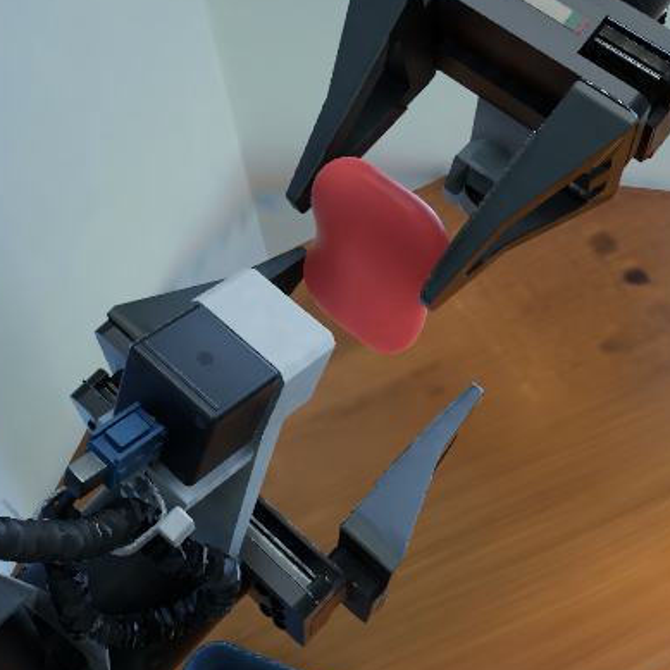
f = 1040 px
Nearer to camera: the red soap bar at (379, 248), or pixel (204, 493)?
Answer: Pixel (204, 493).
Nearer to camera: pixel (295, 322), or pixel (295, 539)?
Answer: Pixel (295, 322).
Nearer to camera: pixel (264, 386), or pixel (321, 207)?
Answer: Pixel (264, 386).
